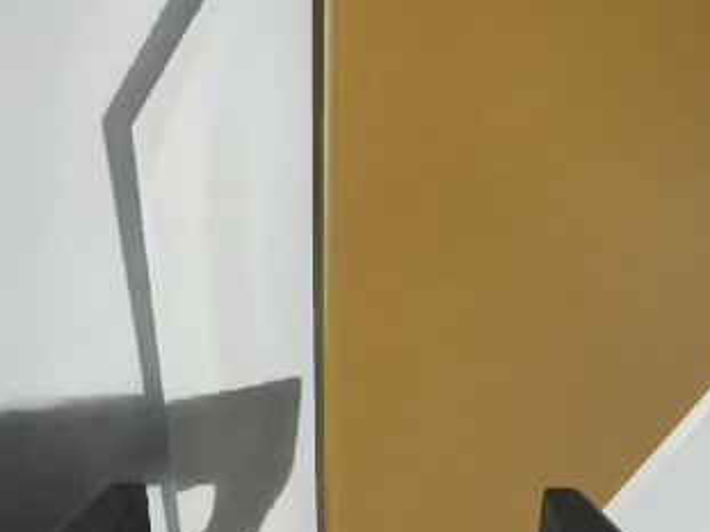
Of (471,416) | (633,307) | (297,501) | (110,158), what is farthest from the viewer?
(633,307)

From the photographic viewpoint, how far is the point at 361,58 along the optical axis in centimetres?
11.6

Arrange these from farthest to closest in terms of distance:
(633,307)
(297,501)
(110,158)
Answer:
1. (633,307)
2. (297,501)
3. (110,158)

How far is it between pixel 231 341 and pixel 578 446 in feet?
0.351

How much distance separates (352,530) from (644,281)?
0.228ft

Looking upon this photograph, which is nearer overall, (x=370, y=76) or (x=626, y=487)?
(x=370, y=76)

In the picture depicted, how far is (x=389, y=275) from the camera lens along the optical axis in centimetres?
13.9

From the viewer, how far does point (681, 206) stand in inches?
7.98

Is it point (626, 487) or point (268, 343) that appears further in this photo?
point (626, 487)

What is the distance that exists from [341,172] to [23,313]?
3.3 centimetres

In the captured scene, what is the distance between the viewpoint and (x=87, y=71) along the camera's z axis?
9.8 centimetres

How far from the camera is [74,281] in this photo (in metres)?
0.107

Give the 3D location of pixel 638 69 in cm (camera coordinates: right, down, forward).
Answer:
(3.5, -2.4, 16.6)

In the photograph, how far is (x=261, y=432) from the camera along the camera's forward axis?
135 mm

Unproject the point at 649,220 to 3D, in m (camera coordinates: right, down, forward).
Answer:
(0.043, -0.007, 0.194)

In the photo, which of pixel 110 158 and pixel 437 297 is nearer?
pixel 110 158

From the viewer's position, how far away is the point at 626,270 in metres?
0.196

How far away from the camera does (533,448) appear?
0.654ft

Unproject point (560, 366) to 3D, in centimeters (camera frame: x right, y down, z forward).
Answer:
(3.0, 1.4, 19.3)

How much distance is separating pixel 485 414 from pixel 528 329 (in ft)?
0.042

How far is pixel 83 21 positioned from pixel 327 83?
2.5 cm

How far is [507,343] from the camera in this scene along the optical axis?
173mm

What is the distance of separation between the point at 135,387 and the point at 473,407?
0.214 ft
